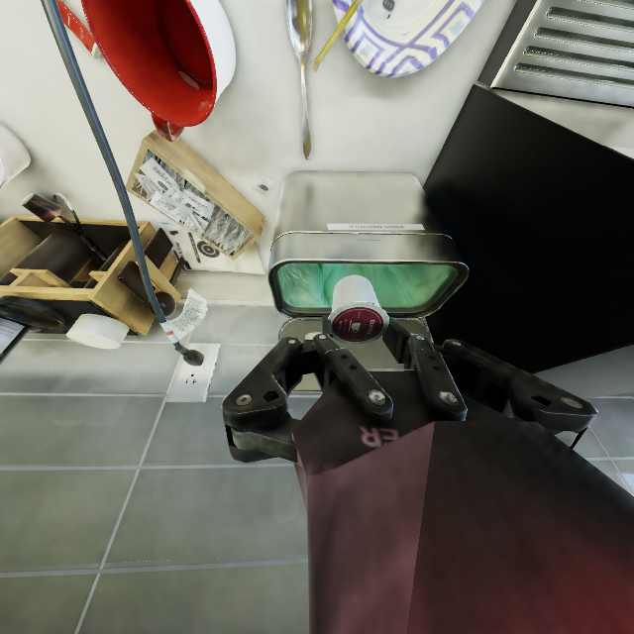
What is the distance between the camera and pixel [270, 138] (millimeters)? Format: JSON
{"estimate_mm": 291}
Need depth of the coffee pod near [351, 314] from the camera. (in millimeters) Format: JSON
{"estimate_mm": 151}
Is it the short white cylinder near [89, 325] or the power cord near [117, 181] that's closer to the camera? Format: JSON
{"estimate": "power cord"}
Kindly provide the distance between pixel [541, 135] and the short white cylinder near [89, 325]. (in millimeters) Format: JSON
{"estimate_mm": 604}
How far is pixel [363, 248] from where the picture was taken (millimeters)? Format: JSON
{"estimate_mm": 223}
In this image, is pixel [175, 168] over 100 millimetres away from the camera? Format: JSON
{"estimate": true}
